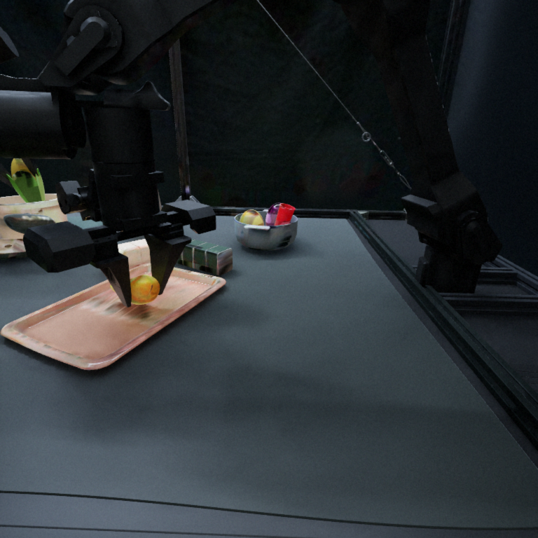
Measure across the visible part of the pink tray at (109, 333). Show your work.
True size ≈ 22.4 cm
Opposite edges: (38, 353), (213, 276)
Apparent size = √((213 − 38)² + (353 − 276)²) = 191 px
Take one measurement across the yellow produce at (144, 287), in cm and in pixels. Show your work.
True size ≈ 3.3 cm
Opposite edges: (144, 274), (145, 303)
Apparent size = √((145 − 144)² + (303 − 274)²) = 29 px
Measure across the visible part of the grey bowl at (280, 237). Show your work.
True size ≈ 11.3 cm
Opposite edges: (234, 230), (296, 230)
Apparent size = 296 − 234 = 62 px
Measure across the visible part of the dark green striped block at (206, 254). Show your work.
True size ≈ 4.5 cm
Opposite edges: (202, 270), (209, 243)
Apparent size = √((209 − 202)² + (270 − 243)²) = 28 px
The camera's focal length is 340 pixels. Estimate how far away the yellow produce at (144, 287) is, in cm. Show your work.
Distance from the camera = focal length × true size ÷ apparent size = 340 × 3.3 ÷ 29 = 38.7 cm
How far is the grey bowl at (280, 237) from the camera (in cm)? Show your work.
Distance from the camera = focal length × true size ÷ apparent size = 340 × 11.3 ÷ 62 = 62.0 cm
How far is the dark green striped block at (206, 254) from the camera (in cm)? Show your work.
Distance from the camera = focal length × true size ÷ apparent size = 340 × 4.5 ÷ 28 = 54.6 cm
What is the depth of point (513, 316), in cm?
41.5
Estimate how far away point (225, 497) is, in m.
0.204
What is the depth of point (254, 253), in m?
0.606
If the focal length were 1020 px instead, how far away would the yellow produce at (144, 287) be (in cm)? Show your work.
Distance from the camera = focal length × true size ÷ apparent size = 1020 × 3.3 ÷ 29 = 116.1 cm
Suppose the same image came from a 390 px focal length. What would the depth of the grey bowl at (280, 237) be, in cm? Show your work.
Distance from the camera = focal length × true size ÷ apparent size = 390 × 11.3 ÷ 62 = 71.1 cm
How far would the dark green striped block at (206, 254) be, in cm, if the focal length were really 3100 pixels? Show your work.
Distance from the camera = focal length × true size ÷ apparent size = 3100 × 4.5 ÷ 28 = 498.2 cm
